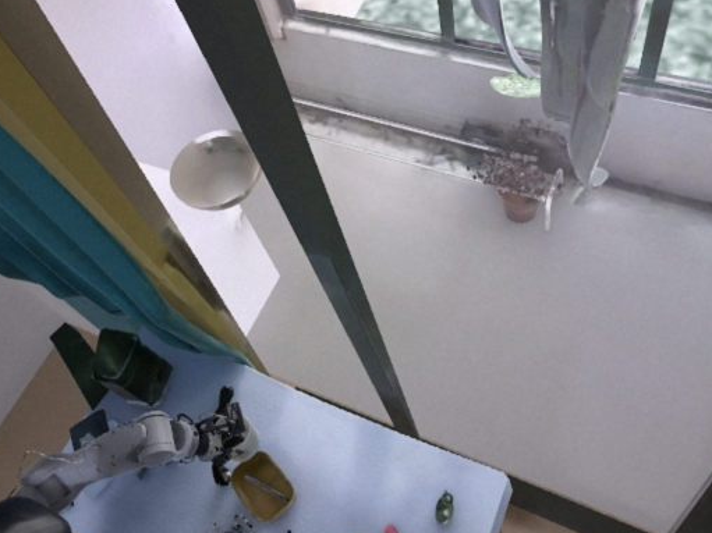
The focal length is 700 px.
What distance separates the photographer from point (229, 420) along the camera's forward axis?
61.17 inches

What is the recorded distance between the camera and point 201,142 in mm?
2569

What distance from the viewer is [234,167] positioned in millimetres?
2603

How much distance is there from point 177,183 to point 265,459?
1.108 meters

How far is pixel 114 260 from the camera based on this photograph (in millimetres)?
1441

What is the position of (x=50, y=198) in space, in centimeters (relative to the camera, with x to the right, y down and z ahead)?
(-55.2, -12.3, 125.3)

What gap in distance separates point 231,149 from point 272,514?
1349 mm

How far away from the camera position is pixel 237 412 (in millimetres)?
1588

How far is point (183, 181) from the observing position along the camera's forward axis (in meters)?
2.526

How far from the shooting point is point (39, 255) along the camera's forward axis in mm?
1653

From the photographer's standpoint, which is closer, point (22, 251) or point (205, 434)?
point (205, 434)

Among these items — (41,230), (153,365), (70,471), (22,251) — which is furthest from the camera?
(153,365)

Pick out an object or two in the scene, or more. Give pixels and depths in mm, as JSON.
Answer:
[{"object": "dark upright container", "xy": [114, 348], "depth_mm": 1870}, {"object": "mustard-yellow container", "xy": [250, 497], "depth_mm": 1829}, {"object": "shiny round basin", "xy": [222, 178], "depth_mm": 2587}]

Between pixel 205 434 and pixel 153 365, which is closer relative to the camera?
pixel 205 434

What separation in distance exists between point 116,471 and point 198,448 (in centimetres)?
17.9

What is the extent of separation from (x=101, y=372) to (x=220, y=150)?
1045mm

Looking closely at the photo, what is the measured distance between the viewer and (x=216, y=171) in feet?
8.561

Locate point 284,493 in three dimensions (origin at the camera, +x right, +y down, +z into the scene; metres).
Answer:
(-0.184, 0.587, 1.815)
